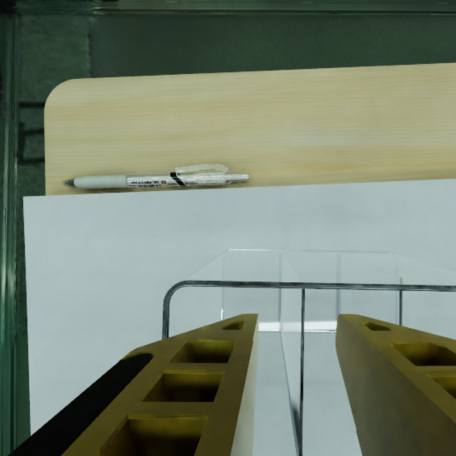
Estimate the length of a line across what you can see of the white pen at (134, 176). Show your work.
Actual size: about 14.1 cm
Edges: (68, 179), (250, 172)
Size in the image = sqrt((250 - 68)^2 + (179 - 172)^2) = 182 px
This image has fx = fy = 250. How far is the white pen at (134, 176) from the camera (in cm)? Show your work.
Depth = focal length * actual size / size in the image = 250 * 14.1 / 182 = 19.4 cm
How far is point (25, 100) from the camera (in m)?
0.847
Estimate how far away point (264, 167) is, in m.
0.199
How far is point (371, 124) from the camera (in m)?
0.200
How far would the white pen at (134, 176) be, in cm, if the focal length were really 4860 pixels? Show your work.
Depth = focal length * actual size / size in the image = 4860 * 14.1 / 182 = 376.5 cm
